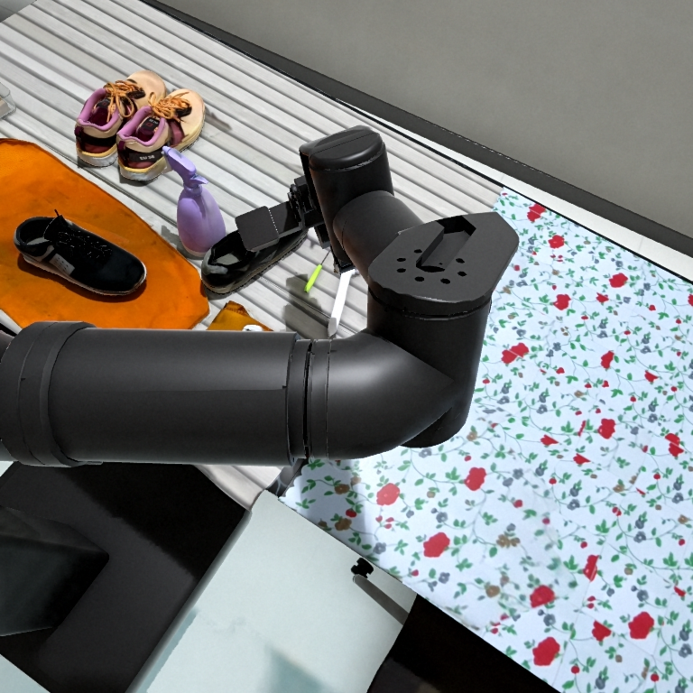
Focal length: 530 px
<question>how far away is the purple spray bottle at (208, 223) from the camera in this shot
I need it in m. Roughly is fine.</question>
<answer>~0.93 metres</answer>
<question>Is the black sneaker at (98, 260) less than 0.39 metres out from the lens?</question>
<answer>no</answer>
<question>Distance of the beige pink sneaker at (168, 119) from the lens (m)? Roughly is fine.</question>
<answer>~1.03 metres</answer>
<question>How far away from the viewer does the surface at (75, 631) sit (m)? Roughly is fine.</question>
<answer>~1.19 metres</answer>
<question>Give me the depth of the surface at (651, 631). I need it in m. Roughly is fine.</question>
<answer>~0.80 metres</answer>
